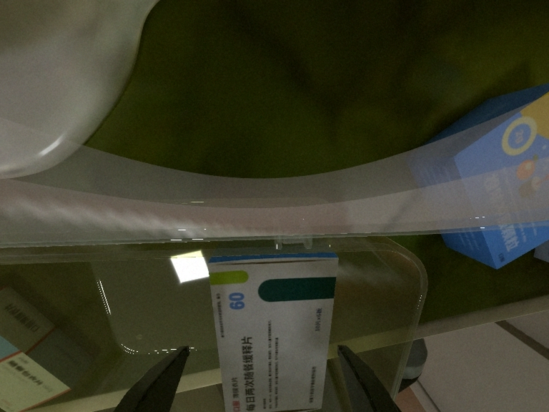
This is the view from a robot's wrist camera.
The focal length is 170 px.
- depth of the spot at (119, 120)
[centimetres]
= 12.1
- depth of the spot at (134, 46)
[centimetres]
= 10.7
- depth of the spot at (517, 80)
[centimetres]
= 13.2
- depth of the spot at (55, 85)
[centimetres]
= 10.3
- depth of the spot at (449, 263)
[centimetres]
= 17.6
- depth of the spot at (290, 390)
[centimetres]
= 11.4
